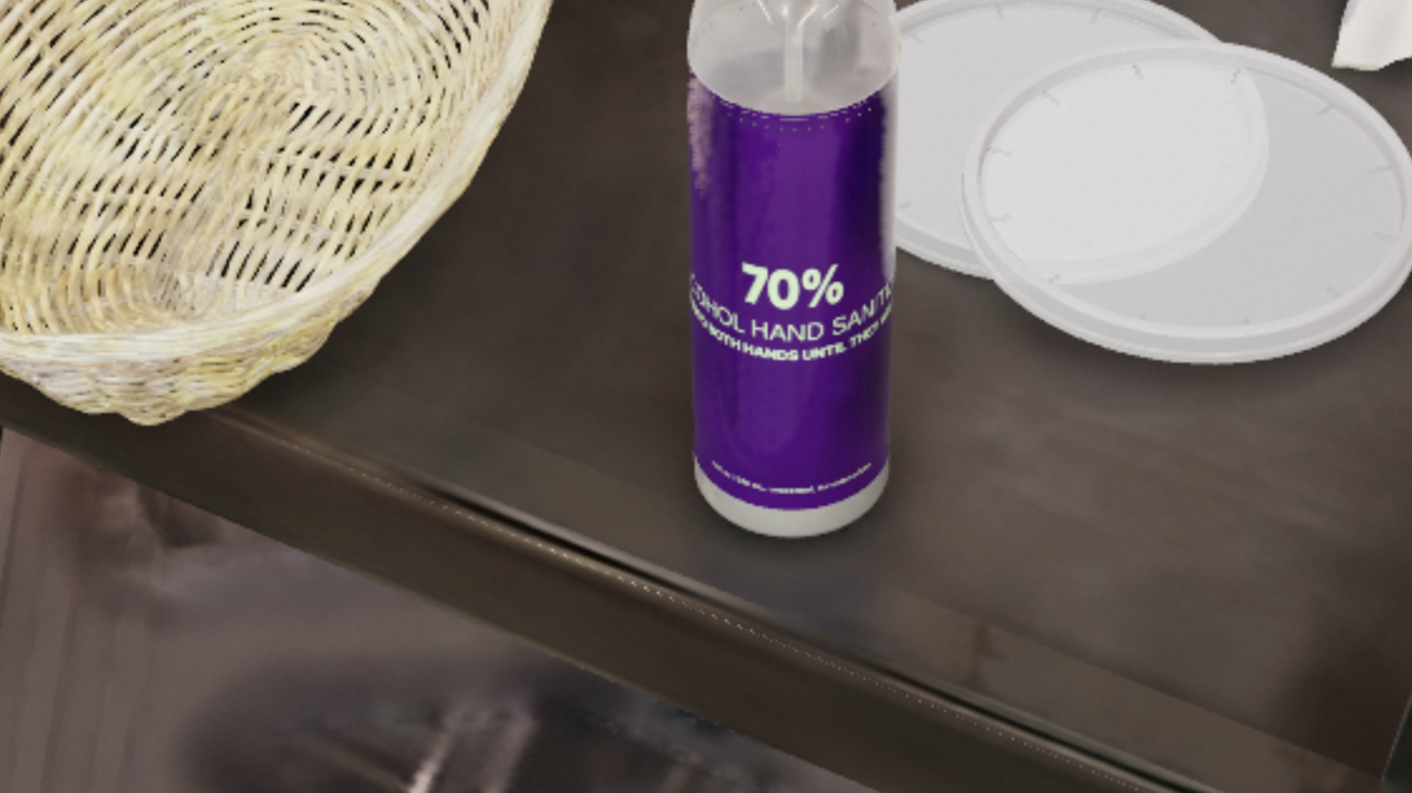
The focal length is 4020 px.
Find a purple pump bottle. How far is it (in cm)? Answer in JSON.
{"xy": [811, 469], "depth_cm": 93.9}
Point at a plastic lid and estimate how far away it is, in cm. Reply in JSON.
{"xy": [1277, 210], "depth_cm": 103.2}
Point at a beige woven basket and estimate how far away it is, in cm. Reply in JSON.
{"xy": [240, 346], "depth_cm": 94.4}
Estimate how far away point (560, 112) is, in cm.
108.0
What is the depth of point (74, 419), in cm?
101.3
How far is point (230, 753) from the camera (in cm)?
127.4
